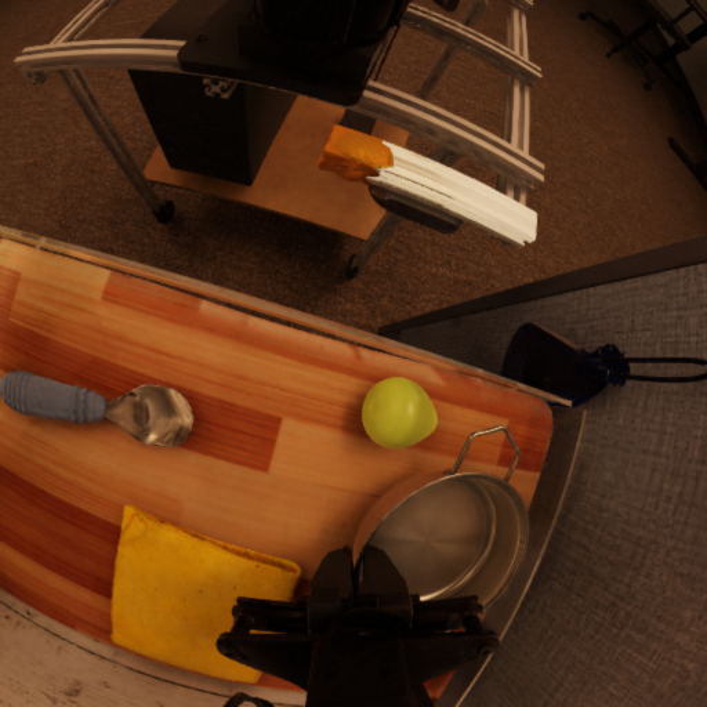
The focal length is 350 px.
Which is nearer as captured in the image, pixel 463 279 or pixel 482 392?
pixel 482 392

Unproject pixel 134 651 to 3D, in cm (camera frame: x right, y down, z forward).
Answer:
(-13.9, 18.9, 13.5)

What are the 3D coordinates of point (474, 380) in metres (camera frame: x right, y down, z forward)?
(0.071, 0.016, 0.197)

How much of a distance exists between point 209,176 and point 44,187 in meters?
0.561

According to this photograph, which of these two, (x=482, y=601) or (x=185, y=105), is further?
(x=185, y=105)

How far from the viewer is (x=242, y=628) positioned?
0.320 ft

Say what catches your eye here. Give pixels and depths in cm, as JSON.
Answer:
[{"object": "green fruit", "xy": [394, 416], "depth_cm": 15.2}, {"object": "spoon", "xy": [158, 414], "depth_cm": 15.8}]

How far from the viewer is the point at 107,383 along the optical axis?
0.506ft

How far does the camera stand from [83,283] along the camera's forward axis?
0.153m

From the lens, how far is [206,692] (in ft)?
0.446

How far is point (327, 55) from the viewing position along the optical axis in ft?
0.502

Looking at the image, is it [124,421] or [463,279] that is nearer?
[124,421]

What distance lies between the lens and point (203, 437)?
16.4 centimetres

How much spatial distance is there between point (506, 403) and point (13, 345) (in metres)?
0.305

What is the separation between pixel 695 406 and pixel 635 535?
3.29 inches

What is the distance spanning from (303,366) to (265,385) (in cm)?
2.1

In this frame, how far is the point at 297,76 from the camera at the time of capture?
17.1cm

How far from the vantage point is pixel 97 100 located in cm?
26.5
